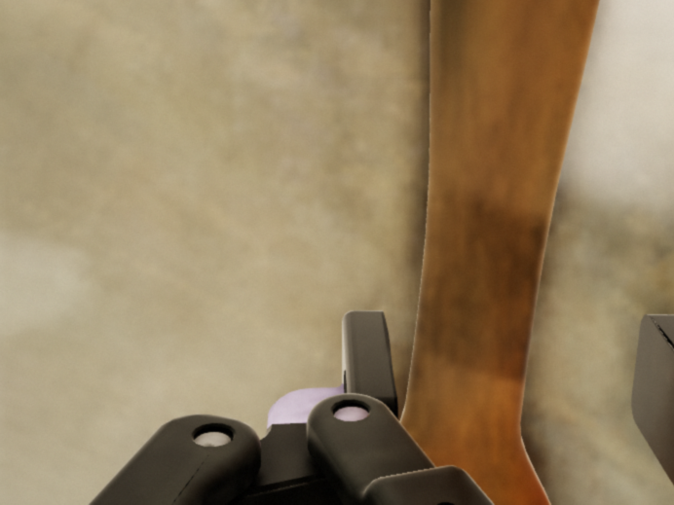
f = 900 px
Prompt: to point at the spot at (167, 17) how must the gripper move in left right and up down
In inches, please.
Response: left 2.5 inches, then up 2.5 inches

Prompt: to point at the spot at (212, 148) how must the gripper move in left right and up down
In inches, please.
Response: left 2.2 inches, then up 1.5 inches

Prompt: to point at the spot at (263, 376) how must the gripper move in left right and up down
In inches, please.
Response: left 1.9 inches, then down 0.7 inches

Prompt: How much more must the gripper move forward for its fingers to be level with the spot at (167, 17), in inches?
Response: 0.4 inches

